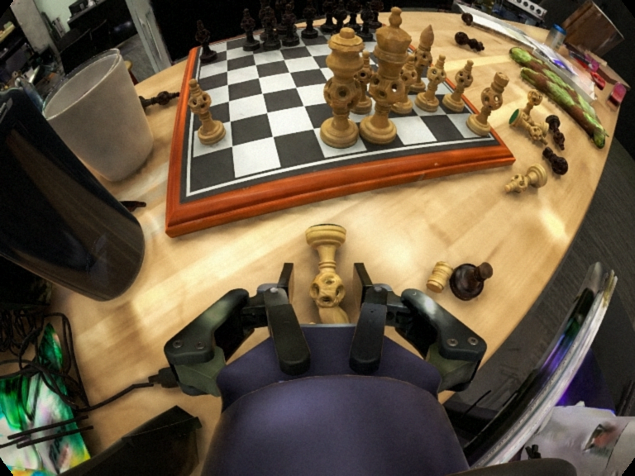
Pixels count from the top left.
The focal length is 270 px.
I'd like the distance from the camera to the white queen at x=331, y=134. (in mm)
It's about 223 millimeters away.

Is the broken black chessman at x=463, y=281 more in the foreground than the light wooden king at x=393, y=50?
No

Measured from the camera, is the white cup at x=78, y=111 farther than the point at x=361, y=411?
Yes

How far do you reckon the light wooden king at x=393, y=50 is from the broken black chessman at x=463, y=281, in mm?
approx 180 millimeters

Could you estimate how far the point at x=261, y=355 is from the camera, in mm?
I'd estimate 94 millimeters.

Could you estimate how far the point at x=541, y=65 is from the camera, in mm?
Its depth is about 373 millimeters.

